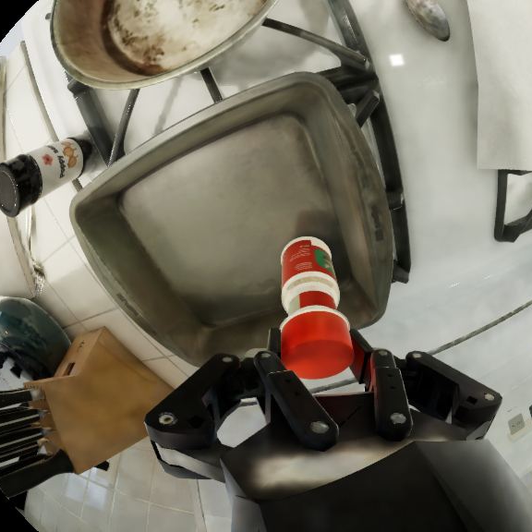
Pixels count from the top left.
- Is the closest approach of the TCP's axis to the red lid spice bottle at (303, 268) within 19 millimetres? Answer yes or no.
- No.
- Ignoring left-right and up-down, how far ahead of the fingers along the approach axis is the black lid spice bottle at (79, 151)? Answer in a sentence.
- In the gripper's forward direction, the gap from the tips to the black lid spice bottle at (79, 151) measures 25 millimetres.
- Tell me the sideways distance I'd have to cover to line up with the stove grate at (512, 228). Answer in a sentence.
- The horizontal offset in the image from the tool tip to the stove grate at (512, 228) is 291 millimetres right.
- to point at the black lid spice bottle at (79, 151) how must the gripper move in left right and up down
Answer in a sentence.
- The sideways and vertical offset from the gripper's axis to the black lid spice bottle at (79, 151) is 207 millimetres left and 155 millimetres up.
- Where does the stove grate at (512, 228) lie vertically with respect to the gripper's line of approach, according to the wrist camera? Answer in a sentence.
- On the wrist cam picture, the stove grate at (512, 228) is away from where the fingers aim, vertically, by 89 millimetres up.
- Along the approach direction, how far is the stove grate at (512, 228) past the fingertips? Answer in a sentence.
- The along-axis distance from the fingertips to the stove grate at (512, 228) works out to 78 millimetres.
